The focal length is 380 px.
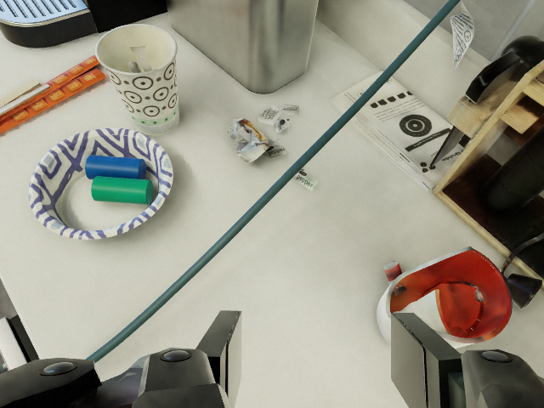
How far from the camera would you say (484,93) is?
38.4cm

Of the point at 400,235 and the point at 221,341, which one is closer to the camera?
the point at 221,341

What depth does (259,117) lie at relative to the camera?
544mm

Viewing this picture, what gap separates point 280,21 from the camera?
47.5cm

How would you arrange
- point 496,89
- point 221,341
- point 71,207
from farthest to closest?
1. point 71,207
2. point 496,89
3. point 221,341

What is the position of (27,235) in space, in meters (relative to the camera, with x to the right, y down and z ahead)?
(-0.269, 0.035, 0.432)

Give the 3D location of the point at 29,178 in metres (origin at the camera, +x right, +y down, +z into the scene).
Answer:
(-0.291, -0.031, 0.471)

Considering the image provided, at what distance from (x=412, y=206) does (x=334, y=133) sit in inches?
7.57

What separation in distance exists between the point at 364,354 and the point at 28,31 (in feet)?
2.049

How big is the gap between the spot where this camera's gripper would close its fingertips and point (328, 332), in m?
0.298

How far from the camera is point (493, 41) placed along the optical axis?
0.473m

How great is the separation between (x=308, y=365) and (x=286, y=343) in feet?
0.100

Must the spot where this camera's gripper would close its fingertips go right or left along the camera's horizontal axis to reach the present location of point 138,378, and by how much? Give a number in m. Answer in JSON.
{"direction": "left", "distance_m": 0.041}

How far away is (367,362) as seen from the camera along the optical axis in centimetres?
38.4

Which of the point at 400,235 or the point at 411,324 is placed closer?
the point at 411,324

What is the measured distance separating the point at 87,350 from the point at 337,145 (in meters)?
0.384

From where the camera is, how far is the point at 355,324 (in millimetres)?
403

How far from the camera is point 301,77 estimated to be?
0.598m

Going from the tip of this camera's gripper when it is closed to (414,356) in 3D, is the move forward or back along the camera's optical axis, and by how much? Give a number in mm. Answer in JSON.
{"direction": "back", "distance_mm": 25}

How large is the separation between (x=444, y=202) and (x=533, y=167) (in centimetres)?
11.3

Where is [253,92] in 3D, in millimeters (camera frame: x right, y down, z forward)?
(-27, -168, 571)

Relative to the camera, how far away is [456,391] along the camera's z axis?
0.072 metres

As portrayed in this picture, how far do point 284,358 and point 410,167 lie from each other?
30.5cm

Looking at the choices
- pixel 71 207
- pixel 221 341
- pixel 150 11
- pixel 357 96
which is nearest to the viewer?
pixel 221 341

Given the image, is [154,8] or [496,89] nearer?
[496,89]

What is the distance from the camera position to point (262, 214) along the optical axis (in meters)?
0.465

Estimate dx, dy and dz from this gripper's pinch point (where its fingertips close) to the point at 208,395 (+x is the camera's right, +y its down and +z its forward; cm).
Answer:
(-2.3, -1.9, -6.8)
